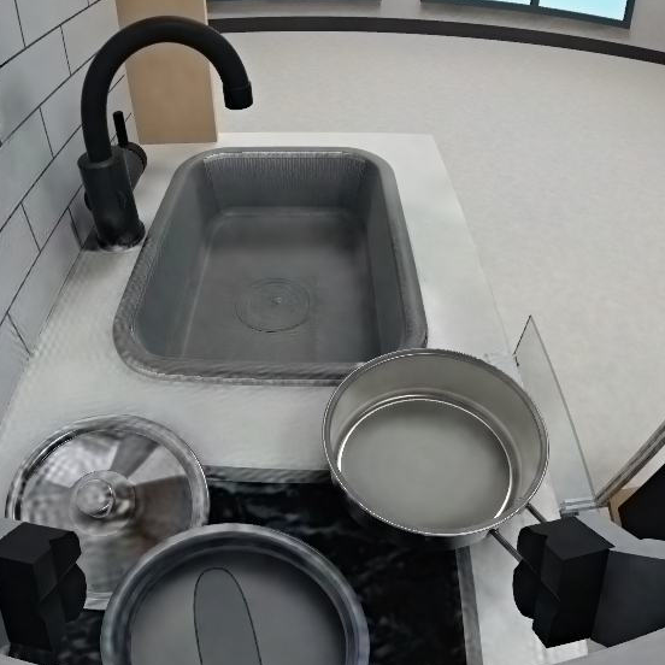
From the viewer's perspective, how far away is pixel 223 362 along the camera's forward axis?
26.6cm

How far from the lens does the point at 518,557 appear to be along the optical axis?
17.2 cm

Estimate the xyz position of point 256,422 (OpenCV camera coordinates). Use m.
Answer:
(-0.037, 0.044, 0.249)

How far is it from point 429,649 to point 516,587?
0.12 meters

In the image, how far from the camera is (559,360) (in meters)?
1.15

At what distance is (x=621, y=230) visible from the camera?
1495mm

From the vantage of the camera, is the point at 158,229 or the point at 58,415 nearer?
the point at 58,415

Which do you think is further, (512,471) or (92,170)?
(92,170)

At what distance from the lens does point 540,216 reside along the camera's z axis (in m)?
1.53

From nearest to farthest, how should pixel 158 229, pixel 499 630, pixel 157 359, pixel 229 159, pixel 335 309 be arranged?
pixel 499 630
pixel 157 359
pixel 158 229
pixel 335 309
pixel 229 159

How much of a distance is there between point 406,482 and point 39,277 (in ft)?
0.77

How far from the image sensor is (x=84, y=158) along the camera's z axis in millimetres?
289

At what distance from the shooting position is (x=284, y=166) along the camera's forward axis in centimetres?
42.6

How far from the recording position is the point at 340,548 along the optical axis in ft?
0.67

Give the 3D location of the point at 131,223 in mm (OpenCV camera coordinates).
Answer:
(-136, -71, 324)

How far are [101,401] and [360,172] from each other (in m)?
0.29
